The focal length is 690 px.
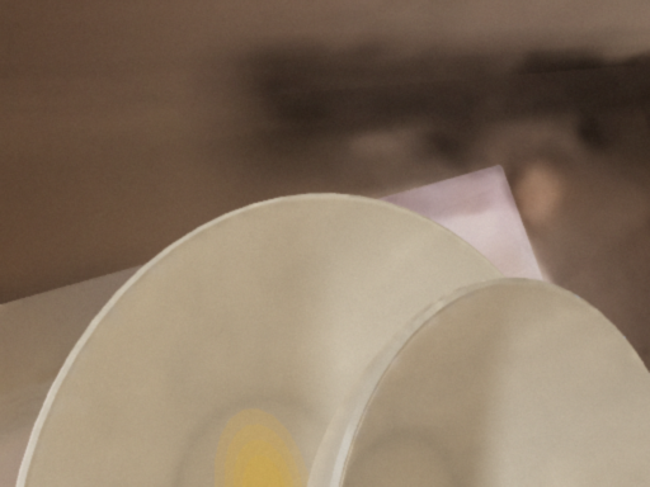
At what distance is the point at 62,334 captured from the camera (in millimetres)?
205

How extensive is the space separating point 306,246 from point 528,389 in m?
0.07

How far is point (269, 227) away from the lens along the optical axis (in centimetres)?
17.9

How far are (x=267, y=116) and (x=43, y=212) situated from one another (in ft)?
0.30

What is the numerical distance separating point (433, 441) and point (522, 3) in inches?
7.22

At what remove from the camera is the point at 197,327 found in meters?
0.19

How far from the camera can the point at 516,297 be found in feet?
0.46

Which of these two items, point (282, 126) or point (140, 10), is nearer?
point (140, 10)

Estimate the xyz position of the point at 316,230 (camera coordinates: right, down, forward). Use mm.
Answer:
(-2, -4, 190)

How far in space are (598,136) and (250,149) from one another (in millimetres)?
209

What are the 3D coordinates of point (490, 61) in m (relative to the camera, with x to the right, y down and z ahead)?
(0.078, -0.086, 0.326)

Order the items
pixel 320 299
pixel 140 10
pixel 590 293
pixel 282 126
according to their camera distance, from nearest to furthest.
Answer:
pixel 140 10 → pixel 320 299 → pixel 282 126 → pixel 590 293

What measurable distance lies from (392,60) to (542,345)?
0.17m

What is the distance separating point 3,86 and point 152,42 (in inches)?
1.84

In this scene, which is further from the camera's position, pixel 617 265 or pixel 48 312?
pixel 617 265

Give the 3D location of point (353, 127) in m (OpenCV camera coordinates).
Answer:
(0.012, -0.048, 0.289)

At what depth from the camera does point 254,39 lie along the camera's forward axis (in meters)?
0.23

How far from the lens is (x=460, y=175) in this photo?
0.31 m

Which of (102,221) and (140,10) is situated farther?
(102,221)

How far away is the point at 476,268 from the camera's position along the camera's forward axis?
0.21 meters

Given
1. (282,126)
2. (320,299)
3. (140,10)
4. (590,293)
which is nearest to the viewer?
(140,10)

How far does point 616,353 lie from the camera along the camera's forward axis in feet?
0.50

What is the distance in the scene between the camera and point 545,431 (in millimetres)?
166
